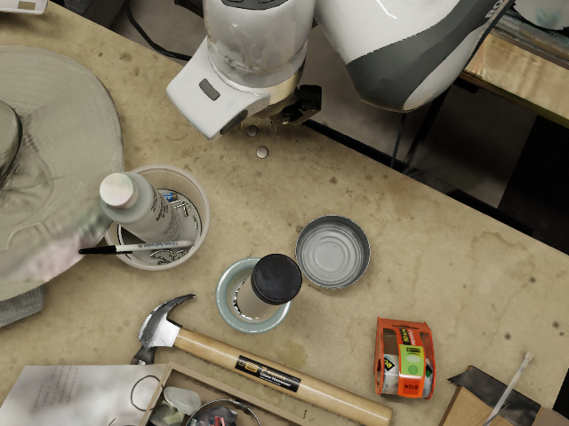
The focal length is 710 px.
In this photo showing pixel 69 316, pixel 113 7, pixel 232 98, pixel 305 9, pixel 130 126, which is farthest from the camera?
pixel 113 7

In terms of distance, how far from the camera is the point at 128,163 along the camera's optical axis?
33.53 inches

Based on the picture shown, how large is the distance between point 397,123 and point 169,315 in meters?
1.185

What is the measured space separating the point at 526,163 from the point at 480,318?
1124 millimetres

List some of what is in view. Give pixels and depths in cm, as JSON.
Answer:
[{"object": "clear plastic tub", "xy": [172, 177], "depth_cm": 80.6}, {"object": "white ballpoint pen", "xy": [111, 249], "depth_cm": 74.7}, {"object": "white bottle", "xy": [160, 222], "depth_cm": 74.2}, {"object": "round metal tin", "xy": [324, 241], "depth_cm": 84.0}, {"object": "wooden handled hammer", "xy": [255, 367], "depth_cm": 78.6}, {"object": "orange tape dispenser", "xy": [401, 361], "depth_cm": 74.3}]

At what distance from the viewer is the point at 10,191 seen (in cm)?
77.0

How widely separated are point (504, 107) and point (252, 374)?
1.337 m

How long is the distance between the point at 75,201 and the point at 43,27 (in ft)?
0.868

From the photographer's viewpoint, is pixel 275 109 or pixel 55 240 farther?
pixel 55 240

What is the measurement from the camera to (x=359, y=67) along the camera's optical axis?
1.792 feet

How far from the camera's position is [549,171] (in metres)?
1.847

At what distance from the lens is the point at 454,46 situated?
514 millimetres

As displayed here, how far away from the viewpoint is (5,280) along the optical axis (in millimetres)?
726

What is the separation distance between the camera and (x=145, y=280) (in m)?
0.822

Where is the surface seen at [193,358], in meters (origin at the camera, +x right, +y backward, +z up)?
(-0.103, -0.805, -0.166)

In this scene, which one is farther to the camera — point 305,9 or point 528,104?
point 528,104

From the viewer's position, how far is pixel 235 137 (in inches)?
34.05

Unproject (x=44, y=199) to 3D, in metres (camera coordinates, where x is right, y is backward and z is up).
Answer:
(-0.258, -0.761, 0.015)
